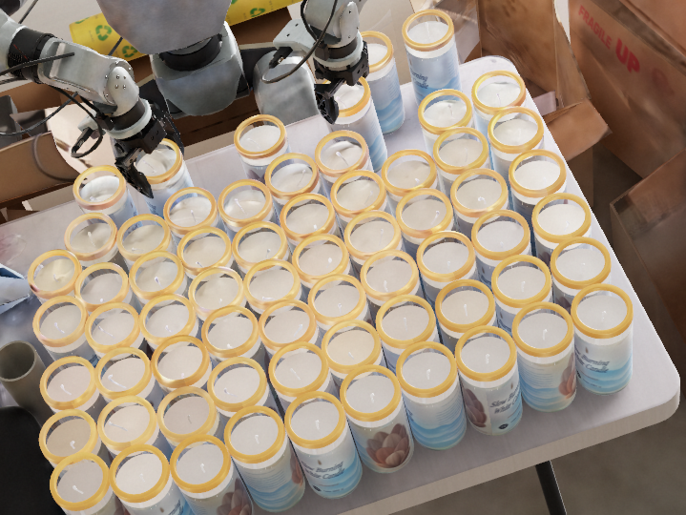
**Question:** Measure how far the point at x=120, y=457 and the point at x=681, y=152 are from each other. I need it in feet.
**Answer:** 4.3

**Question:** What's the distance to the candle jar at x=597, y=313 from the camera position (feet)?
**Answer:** 5.5

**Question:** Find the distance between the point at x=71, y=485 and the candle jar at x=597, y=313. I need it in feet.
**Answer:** 2.1

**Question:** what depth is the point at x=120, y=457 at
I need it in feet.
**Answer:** 5.4

